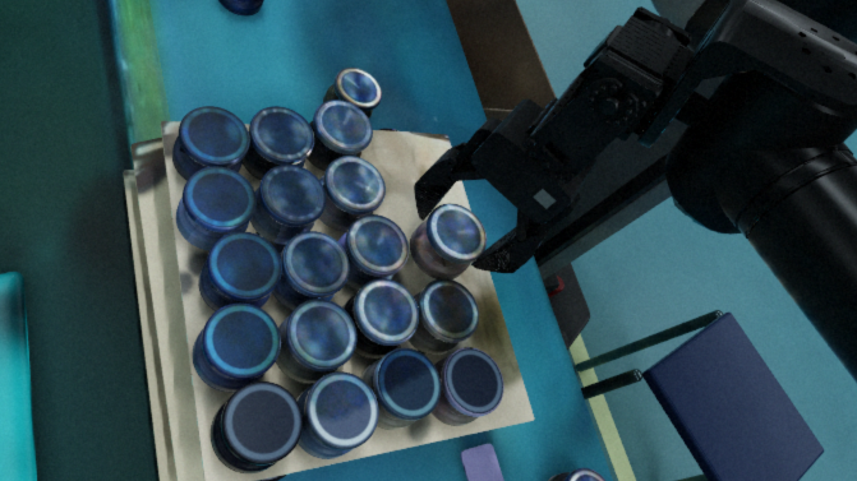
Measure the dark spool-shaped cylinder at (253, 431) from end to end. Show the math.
Physical size ≈ 7.2 cm
Edge pixels: (222, 462), (291, 394)
Size in the image = √((291 - 222)² + (462 - 394)²) = 97 px
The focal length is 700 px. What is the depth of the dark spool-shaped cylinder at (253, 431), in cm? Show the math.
Distance = focal length × physical size / size in the image = 700 × 7.2 / 97 = 52.0 cm
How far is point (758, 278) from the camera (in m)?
2.205
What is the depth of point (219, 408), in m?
0.556
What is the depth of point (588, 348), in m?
1.774
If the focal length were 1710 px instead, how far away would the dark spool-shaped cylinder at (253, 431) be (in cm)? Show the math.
Distance = focal length × physical size / size in the image = 1710 × 7.2 / 97 = 126.9 cm
